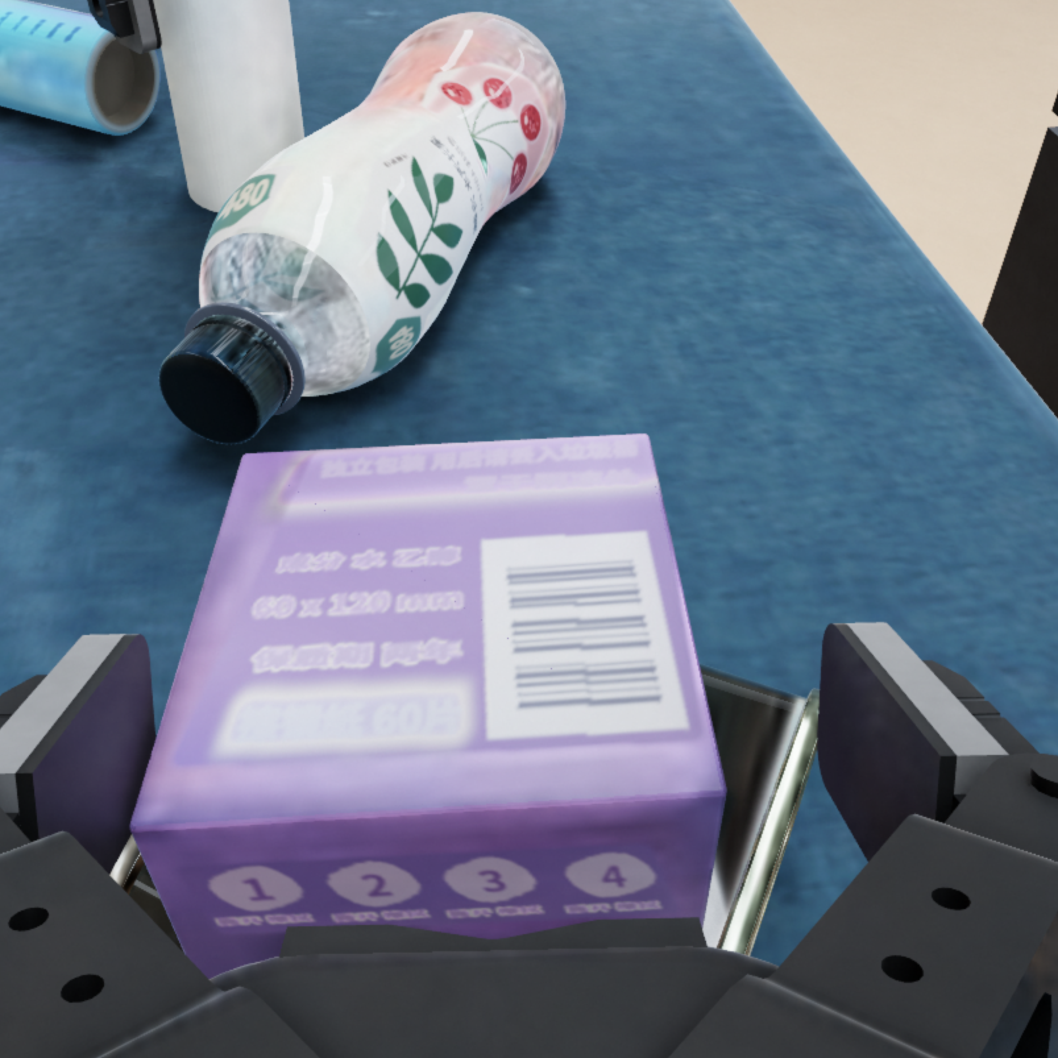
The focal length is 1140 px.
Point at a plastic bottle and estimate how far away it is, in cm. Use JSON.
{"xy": [360, 258], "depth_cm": 30.4}
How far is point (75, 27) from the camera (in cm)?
44.9
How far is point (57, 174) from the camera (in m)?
0.448
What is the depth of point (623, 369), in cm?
35.6
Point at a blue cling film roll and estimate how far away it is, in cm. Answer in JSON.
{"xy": [4, 52], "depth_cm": 45.6}
